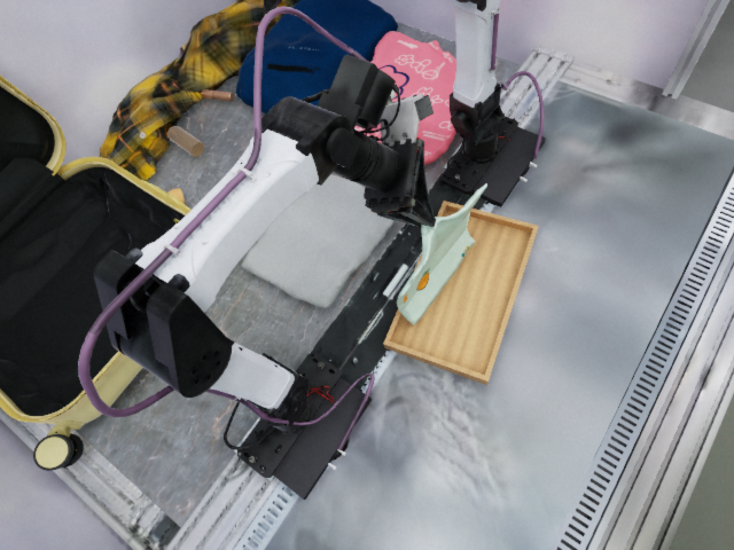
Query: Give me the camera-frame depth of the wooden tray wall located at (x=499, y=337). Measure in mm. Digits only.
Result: 792
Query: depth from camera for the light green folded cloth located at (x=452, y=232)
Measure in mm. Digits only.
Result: 796
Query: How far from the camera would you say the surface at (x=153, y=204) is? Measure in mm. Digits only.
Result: 951
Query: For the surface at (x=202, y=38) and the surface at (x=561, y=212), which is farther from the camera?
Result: surface at (x=202, y=38)
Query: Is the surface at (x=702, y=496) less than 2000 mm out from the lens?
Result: yes
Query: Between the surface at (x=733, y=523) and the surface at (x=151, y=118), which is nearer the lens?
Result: surface at (x=151, y=118)
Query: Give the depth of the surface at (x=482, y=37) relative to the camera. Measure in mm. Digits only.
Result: 727
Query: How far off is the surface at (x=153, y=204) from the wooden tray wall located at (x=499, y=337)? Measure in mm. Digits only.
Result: 681
